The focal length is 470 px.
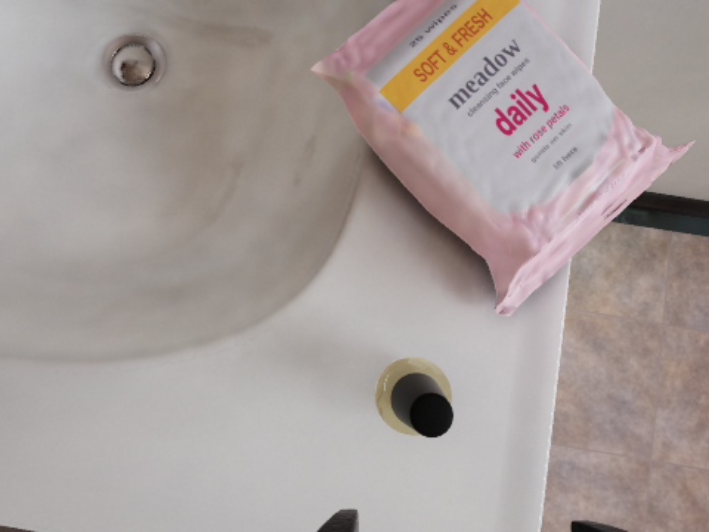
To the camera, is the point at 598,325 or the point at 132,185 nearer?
the point at 132,185

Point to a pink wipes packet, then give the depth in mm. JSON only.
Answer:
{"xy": [482, 157], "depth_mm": 205}

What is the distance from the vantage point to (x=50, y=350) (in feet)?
0.785

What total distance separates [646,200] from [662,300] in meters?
0.234

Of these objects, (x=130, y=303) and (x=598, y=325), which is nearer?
(x=130, y=303)

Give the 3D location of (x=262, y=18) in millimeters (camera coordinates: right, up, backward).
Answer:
(-71, 190, -360)

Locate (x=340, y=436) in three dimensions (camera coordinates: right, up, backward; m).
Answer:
(-0.007, -0.083, -0.230)

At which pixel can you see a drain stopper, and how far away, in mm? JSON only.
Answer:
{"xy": [138, 61], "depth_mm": 383}

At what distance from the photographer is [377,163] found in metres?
0.246

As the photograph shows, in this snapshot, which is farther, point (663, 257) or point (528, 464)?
point (663, 257)

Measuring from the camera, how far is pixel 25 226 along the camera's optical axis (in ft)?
1.143

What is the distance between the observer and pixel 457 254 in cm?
24.2

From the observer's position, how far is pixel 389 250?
0.791 ft

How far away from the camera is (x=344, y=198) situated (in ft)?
0.822

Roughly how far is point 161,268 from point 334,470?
19.4 centimetres

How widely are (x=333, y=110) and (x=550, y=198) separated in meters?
0.158

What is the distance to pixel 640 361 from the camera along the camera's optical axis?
42.18 inches

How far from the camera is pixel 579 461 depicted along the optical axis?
104.3cm
